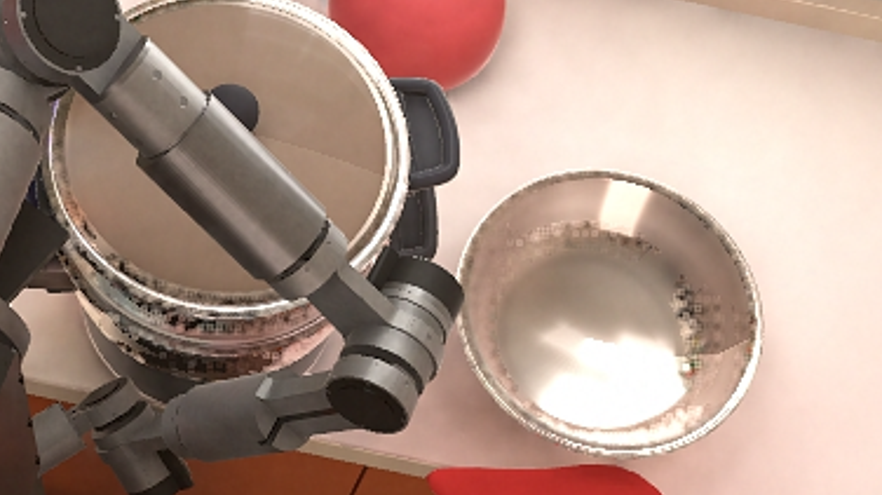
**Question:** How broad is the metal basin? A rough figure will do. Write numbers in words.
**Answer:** twenty-nine centimetres

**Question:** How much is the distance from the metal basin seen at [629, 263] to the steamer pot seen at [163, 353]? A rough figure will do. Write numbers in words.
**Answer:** fifty-three centimetres

